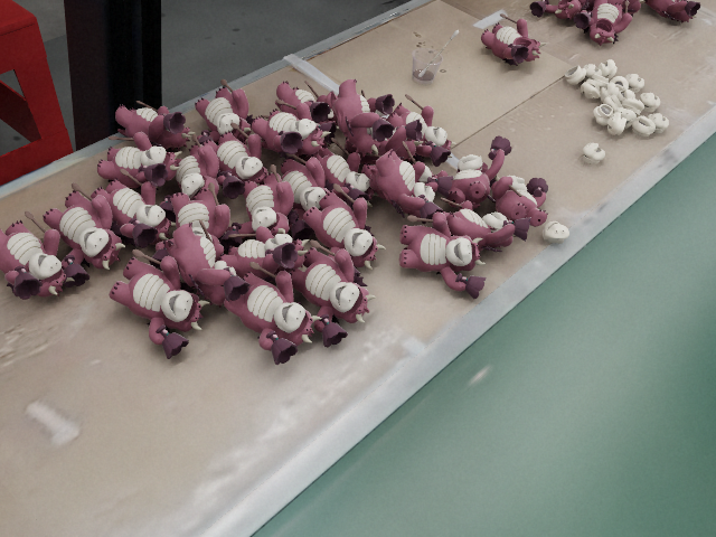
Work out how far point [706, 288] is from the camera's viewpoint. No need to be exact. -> approximately 37 inches
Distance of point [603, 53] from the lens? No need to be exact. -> approximately 50 inches
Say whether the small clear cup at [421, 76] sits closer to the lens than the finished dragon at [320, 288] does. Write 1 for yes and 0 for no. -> 0
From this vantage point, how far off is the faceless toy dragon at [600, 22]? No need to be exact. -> approximately 50 inches
